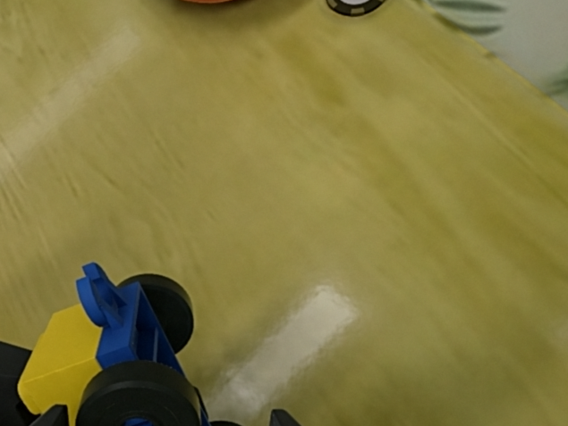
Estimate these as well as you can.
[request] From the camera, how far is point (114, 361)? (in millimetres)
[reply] 98 mm.
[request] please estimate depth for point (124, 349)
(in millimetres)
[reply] 97 mm.
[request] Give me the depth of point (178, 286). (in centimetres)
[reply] 13.7 cm.
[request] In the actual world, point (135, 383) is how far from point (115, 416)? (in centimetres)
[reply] 1.0 cm.
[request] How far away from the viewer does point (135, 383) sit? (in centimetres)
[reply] 9.0 cm.
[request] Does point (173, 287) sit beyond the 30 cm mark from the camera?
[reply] No.
